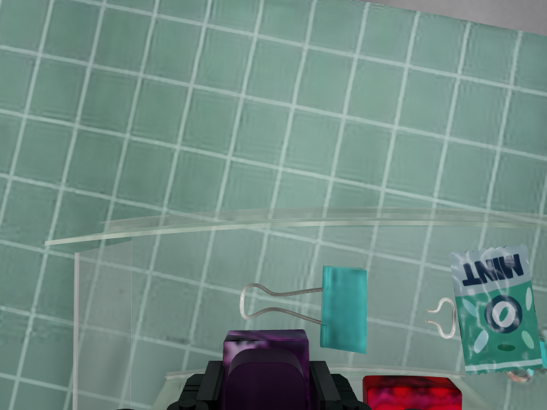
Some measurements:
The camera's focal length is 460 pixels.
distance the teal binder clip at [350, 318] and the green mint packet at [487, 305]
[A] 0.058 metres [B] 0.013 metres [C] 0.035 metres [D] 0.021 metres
[A] 0.058 metres
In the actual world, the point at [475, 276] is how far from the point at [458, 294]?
0.010 metres.
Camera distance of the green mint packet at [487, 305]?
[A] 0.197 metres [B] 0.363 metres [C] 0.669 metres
[A] 0.197 metres
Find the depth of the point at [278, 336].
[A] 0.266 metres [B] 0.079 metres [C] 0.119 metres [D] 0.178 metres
[D] 0.178 metres
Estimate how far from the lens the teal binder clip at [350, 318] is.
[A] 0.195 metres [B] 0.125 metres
[A] 0.195 metres
